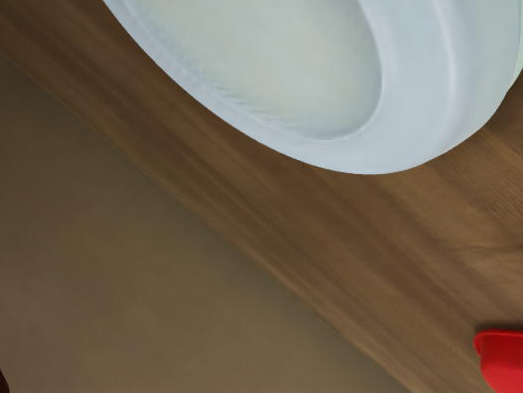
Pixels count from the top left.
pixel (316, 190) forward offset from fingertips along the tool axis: 236 mm.
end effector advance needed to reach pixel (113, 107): 364 mm.
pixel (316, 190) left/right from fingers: Right 19 mm.
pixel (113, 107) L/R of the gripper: Left.
